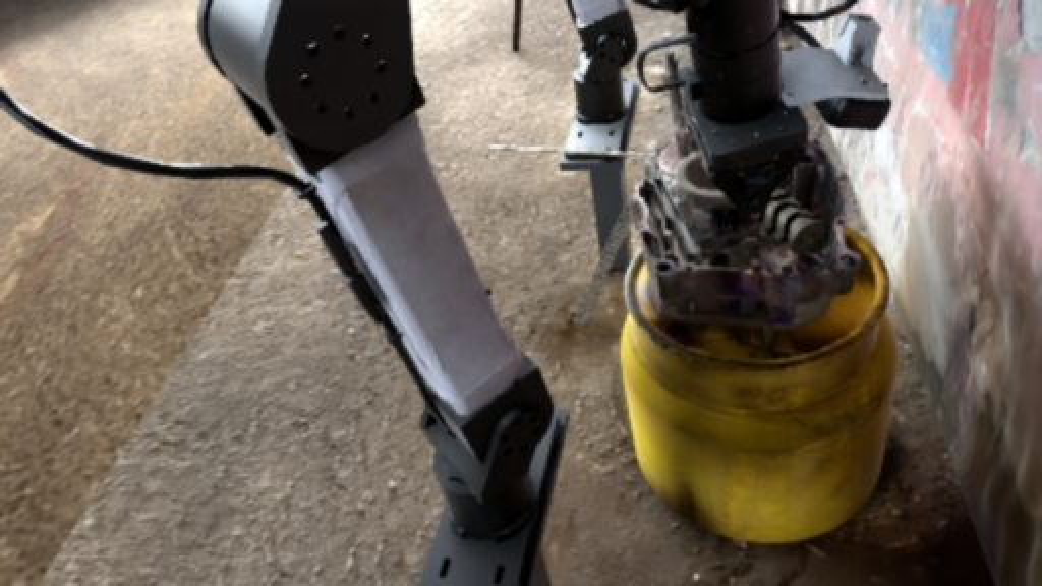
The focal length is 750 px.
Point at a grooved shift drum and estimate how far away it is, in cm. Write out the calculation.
Pixel: (804, 230)
Opposite edges: (779, 240), (807, 209)
Span in the image = √((807 - 779)² + (240 - 209)²) = 42 px
Actual span ≈ 3.6 cm
Depth = focal length × actual span / span in the image = 750 × 3.6 / 42 = 64.3 cm
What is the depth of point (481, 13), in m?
2.06
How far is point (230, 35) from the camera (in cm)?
30.8
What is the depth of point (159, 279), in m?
1.33
